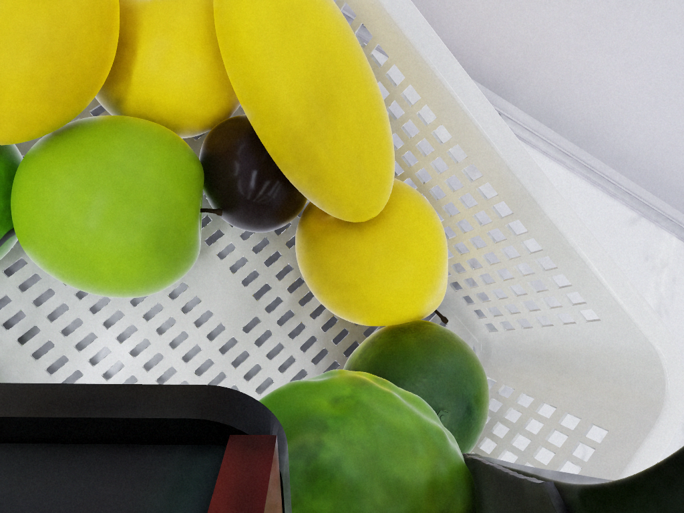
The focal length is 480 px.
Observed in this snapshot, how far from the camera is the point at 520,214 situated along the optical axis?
8.04 inches

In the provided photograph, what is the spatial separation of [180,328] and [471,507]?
17.2cm

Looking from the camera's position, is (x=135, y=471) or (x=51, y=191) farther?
(x=51, y=191)

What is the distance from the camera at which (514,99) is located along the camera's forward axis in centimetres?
32.9

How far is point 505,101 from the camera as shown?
1.095ft

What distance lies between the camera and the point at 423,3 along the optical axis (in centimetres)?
28.5

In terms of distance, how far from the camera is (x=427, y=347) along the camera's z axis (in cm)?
22.0

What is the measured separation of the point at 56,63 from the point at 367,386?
5.41 inches

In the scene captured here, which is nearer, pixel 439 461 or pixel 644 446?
pixel 439 461

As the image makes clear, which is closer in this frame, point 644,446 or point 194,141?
point 644,446

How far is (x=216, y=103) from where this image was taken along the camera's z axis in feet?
0.692

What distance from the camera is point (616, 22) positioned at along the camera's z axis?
243 mm

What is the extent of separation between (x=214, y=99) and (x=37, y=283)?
12.3cm

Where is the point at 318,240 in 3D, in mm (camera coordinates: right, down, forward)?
(-10, -7, 212)

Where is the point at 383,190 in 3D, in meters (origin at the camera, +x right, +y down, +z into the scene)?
(0.016, -0.025, 0.184)

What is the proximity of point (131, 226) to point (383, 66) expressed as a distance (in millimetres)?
120

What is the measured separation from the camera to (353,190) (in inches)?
6.95
